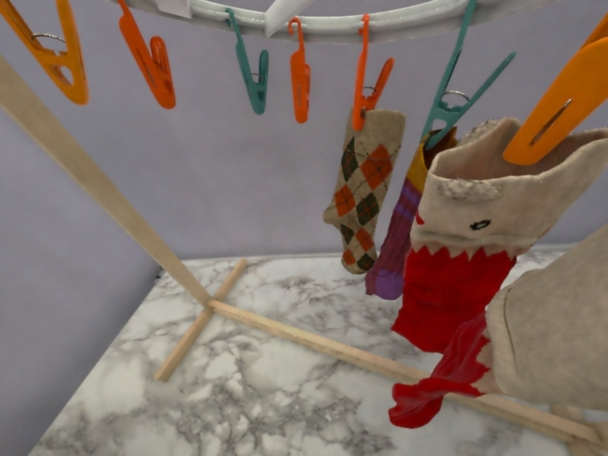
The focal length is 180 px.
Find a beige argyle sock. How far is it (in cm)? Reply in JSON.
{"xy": [366, 172], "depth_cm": 21.5}
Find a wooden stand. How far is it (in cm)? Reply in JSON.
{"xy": [89, 175], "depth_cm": 19.9}
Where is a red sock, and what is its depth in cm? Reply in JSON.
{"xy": [557, 302], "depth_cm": 5.5}
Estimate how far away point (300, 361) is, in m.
0.325
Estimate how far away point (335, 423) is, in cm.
26.4
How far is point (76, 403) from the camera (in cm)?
31.7
